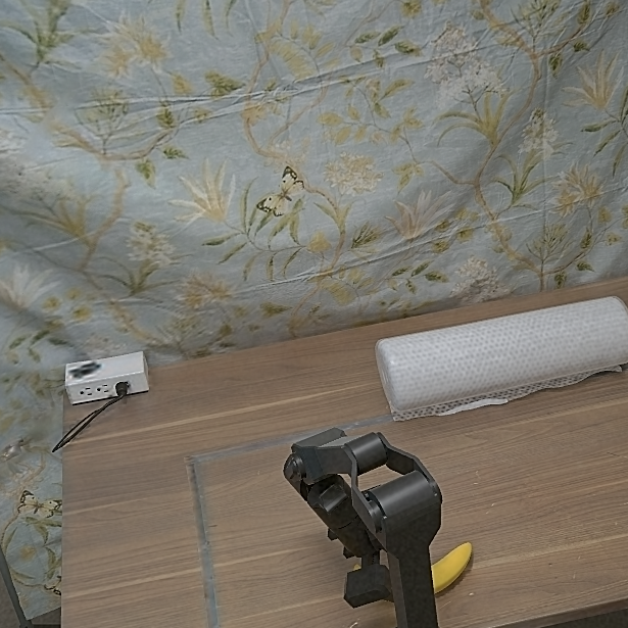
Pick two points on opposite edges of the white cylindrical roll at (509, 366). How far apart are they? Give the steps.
Physical size ≈ 14.1 cm
Edge pixels: (500, 316), (515, 398)
Size in pixels = √((515 - 500)² + (398 - 316)²) = 83 px
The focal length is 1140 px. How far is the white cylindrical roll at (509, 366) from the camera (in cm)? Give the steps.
Depth = focal length × physical size / size in pixels = 1140 × 14.1 / 83 = 193.7 cm
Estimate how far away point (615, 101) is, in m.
1.976
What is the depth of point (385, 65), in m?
1.810
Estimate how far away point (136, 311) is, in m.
1.976
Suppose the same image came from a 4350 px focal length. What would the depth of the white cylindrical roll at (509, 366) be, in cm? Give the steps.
Depth = focal length × physical size / size in pixels = 4350 × 14.1 / 83 = 739.0 cm
